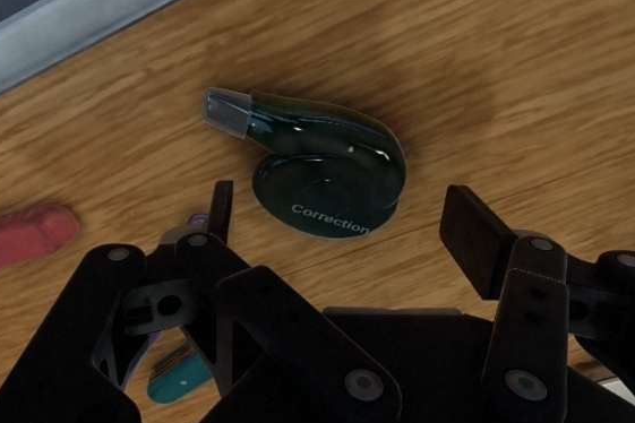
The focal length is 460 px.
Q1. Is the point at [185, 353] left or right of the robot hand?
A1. Left

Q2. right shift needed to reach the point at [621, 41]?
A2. Yes

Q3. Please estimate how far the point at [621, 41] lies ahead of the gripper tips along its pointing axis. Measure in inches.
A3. 0.5 inches

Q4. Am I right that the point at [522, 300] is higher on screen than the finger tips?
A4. No

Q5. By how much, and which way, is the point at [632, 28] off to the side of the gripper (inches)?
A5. Right 4.1 inches

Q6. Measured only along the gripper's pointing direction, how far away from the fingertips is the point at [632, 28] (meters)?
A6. 0.011 meters

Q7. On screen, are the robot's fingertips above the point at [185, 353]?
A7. Yes

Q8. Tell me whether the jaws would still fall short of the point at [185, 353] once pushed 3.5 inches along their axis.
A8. No

